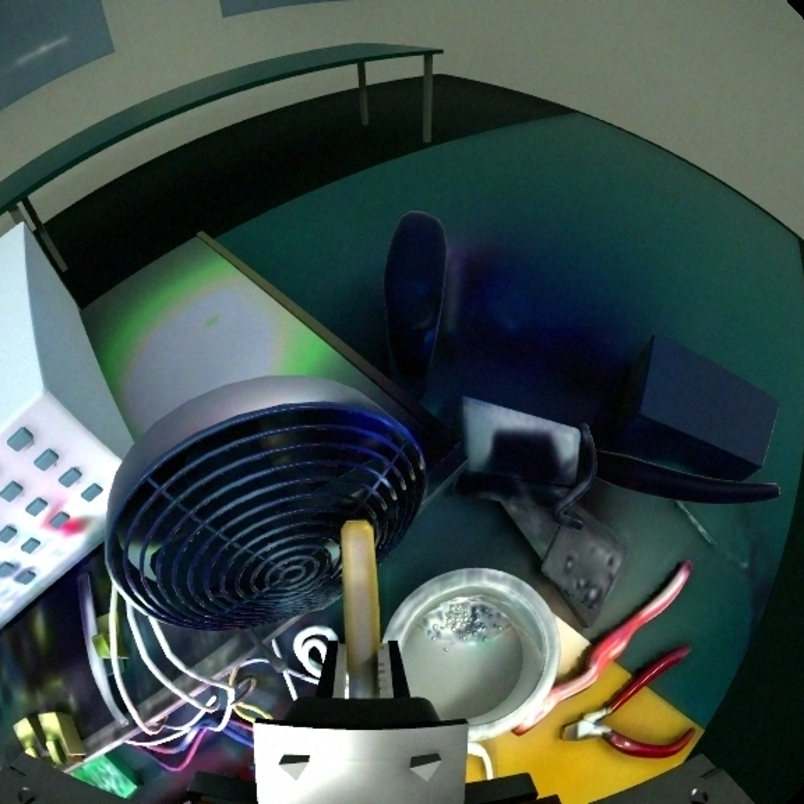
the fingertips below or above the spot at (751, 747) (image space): above
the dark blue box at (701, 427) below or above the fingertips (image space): above
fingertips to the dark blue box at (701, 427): right: 28.8 cm, up: 6.8 cm, forward: 13.2 cm
